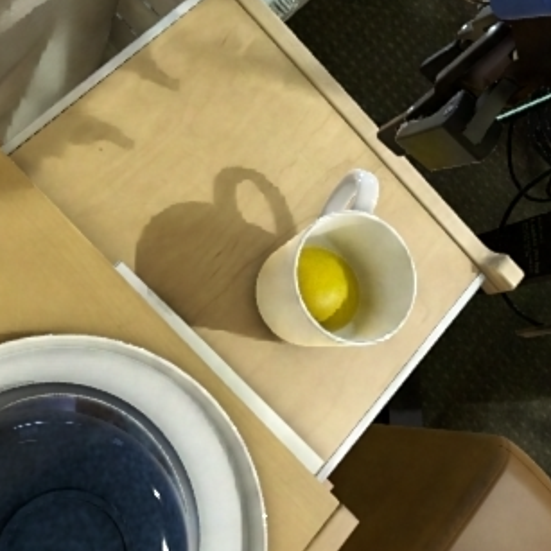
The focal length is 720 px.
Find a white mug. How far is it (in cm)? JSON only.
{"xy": [365, 252], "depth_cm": 53.1}
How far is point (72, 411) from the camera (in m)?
0.41
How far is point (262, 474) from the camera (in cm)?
49.9
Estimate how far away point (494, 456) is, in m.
0.60
